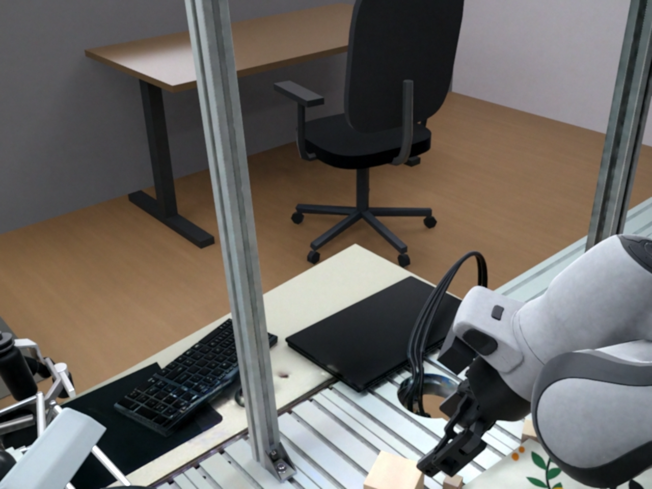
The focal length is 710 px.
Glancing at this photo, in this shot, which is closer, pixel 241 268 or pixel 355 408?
pixel 241 268

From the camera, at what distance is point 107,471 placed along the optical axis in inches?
36.89

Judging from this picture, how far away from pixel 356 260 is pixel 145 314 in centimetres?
139.2

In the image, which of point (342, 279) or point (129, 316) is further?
point (129, 316)

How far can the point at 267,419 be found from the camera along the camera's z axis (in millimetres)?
922

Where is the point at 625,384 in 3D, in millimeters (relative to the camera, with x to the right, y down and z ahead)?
(207, 97, 490)

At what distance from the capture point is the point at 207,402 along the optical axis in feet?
3.45

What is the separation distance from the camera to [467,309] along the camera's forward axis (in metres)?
0.67

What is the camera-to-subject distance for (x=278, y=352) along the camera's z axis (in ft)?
3.79

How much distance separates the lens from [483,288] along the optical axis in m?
0.70

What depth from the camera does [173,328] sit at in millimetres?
2503

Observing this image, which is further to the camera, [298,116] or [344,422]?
[298,116]

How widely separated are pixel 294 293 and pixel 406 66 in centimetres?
143.7

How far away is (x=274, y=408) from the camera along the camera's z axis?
35.85 inches

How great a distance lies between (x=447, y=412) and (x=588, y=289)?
296 mm

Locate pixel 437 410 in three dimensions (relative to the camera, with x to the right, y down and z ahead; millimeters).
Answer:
(333, 496, 2117)

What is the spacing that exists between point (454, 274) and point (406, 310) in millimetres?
103
